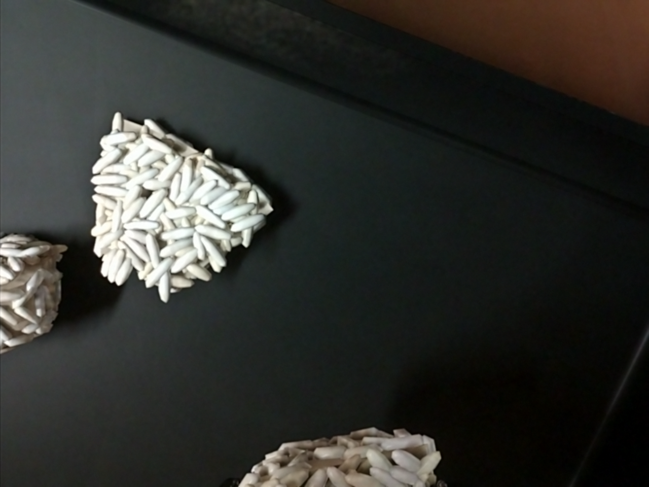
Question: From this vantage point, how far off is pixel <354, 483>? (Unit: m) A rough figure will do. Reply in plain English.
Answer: The estimated depth of pixel <354, 483> from the camera is 0.08 metres.

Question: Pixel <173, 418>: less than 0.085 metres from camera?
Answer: no

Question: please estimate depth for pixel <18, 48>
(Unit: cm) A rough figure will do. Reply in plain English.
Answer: Pixel <18, 48> sits 12 centimetres from the camera.

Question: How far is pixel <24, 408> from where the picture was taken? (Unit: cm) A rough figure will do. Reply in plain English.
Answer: Along the camera's viewing axis, pixel <24, 408> is 13 centimetres out.

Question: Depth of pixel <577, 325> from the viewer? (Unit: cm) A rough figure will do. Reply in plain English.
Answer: From the lens, pixel <577, 325> is about 13 centimetres away.

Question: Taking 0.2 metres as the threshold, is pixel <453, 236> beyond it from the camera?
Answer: no

